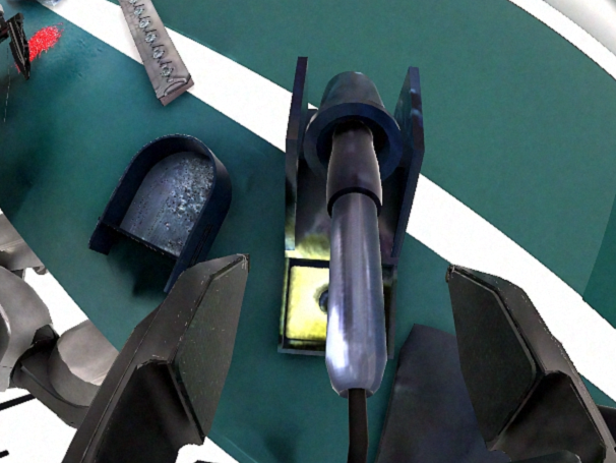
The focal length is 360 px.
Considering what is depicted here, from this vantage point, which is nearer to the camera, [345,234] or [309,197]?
[345,234]

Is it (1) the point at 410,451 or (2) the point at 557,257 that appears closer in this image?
(1) the point at 410,451

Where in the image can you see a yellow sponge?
(306, 282)

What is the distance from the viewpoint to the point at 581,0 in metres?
0.340

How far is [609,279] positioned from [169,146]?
1.295 feet

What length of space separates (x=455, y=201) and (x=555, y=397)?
0.227 m

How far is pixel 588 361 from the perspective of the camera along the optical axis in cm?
21.8

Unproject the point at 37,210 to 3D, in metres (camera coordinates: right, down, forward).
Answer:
(-0.256, -0.020, 0.268)

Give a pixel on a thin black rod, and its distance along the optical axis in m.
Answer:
[357,448], 0.065 m

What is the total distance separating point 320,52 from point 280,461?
34.0 cm

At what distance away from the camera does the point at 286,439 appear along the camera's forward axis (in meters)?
0.217

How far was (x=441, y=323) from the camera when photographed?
0.235 metres

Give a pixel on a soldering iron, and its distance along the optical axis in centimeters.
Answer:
(350, 159), 13.4 centimeters

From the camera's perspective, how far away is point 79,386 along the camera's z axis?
28.7cm

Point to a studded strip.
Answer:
(179,83)

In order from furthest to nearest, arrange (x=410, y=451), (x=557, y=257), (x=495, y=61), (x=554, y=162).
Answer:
(x=495, y=61), (x=554, y=162), (x=557, y=257), (x=410, y=451)

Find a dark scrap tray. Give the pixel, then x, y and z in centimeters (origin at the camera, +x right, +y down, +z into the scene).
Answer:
[144,207], at (-12.9, -1.9, 26.1)

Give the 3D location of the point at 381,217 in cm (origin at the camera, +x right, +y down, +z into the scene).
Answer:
(4.5, -0.9, 21.5)

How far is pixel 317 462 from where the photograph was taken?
212mm

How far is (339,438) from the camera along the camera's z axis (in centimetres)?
21.6

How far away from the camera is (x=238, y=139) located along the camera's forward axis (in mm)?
277

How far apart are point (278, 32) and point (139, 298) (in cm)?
27.1
